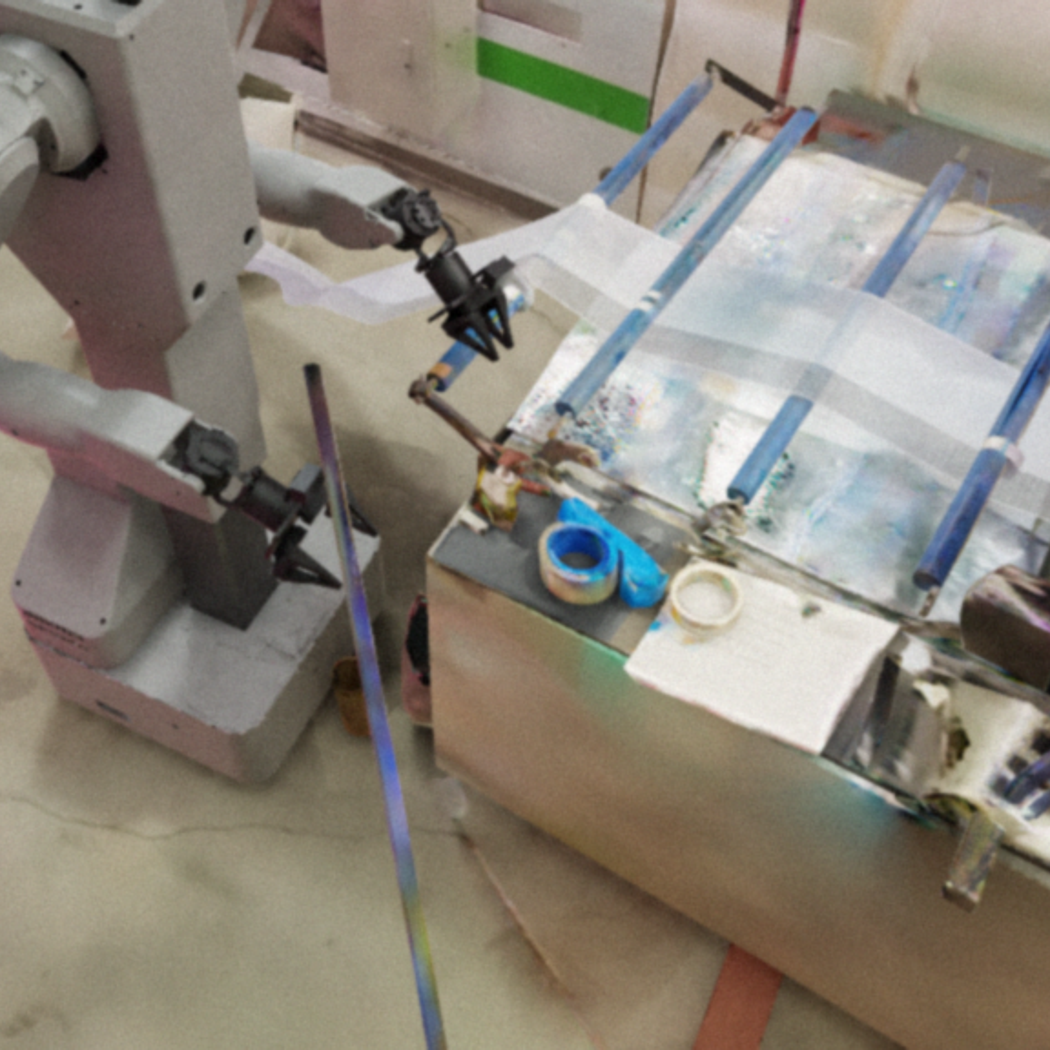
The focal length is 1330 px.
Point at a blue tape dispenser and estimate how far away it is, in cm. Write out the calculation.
Position in the image: (569, 584)
Edges: (545, 528), (642, 606)
Span in the image = sqrt((642 - 545)^2 + (606 - 528)^2) = 124 px
True span: about 16.7 cm
Distance from the camera = focal length * true span / span in the image = 1330 * 16.7 / 124 = 179.1 cm
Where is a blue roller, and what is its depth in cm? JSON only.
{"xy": [635, 163], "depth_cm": 222.8}
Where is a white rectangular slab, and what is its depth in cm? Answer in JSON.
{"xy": [744, 680], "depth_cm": 168.6}
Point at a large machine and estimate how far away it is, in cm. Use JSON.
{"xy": [669, 788], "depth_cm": 190.8}
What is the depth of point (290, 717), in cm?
239.1
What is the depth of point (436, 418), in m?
3.021
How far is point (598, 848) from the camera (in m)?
2.209
